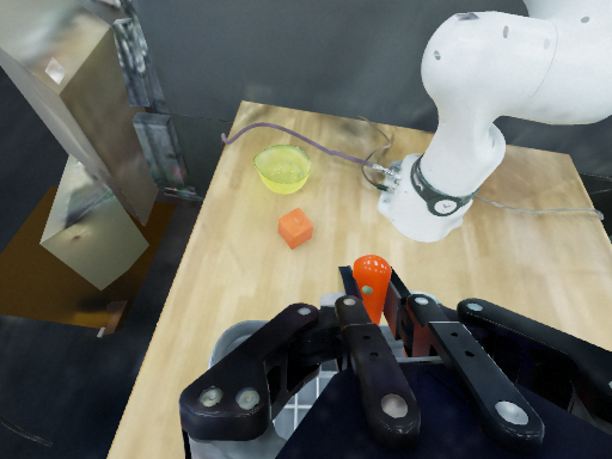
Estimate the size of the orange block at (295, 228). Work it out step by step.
Physical size ≈ 6.9 cm
Edges: (284, 214), (306, 241)
Size in the image = √((306 − 284)² + (241 − 214)²) = 35 px
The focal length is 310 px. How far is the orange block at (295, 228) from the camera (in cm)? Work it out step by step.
Depth = focal length × physical size ÷ size in the image = 310 × 6.9 ÷ 35 = 61.1 cm
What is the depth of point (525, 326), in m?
0.105
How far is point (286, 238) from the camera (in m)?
0.601
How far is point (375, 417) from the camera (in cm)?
6.7
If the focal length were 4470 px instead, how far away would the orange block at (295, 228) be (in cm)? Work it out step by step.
Depth = focal length × physical size ÷ size in the image = 4470 × 6.9 ÷ 35 = 881.2 cm
